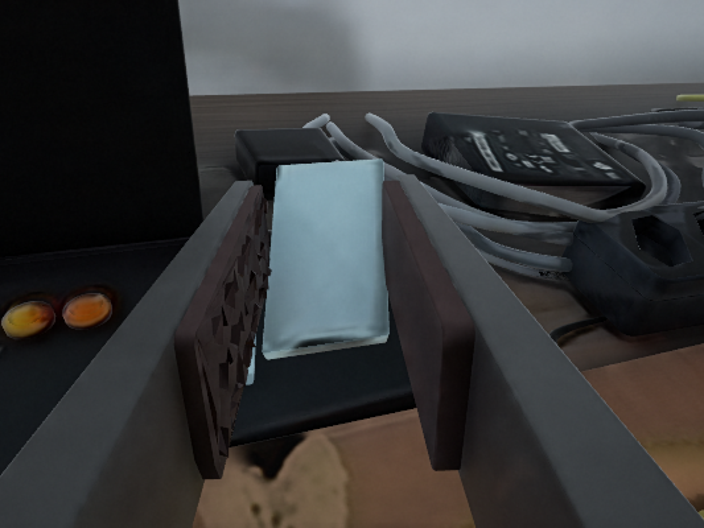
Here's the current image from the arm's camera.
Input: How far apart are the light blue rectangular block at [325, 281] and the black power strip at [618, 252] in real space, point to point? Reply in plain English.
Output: Close to 139mm.
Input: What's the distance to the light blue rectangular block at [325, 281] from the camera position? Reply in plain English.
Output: Approximately 94mm.
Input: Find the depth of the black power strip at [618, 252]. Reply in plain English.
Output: 183mm or so.
